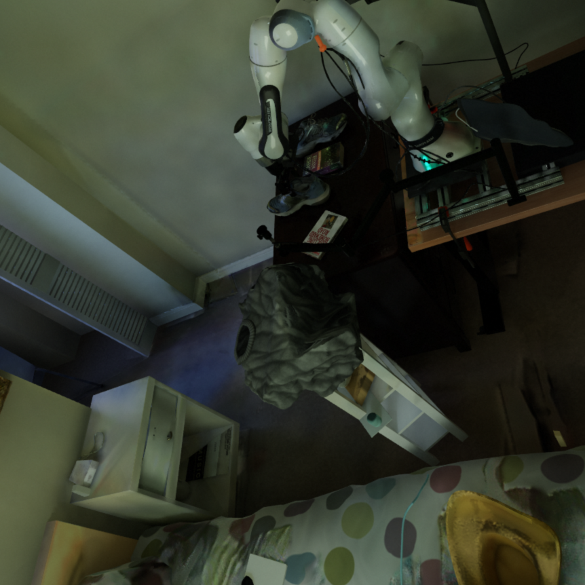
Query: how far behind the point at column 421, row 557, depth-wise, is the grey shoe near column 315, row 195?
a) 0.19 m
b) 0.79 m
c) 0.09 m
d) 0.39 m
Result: d) 0.39 m
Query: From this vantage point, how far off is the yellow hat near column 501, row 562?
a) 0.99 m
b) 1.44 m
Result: b) 1.44 m
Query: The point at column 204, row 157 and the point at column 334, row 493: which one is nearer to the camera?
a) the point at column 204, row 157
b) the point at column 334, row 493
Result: b) the point at column 334, row 493
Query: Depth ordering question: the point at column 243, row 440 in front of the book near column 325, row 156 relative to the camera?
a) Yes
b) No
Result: b) No
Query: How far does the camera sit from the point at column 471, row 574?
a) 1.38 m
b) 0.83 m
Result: a) 1.38 m
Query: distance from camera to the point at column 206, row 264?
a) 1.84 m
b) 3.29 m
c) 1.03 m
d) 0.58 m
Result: b) 3.29 m
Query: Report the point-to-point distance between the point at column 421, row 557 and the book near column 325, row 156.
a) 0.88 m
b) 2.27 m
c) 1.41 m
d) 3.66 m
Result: c) 1.41 m
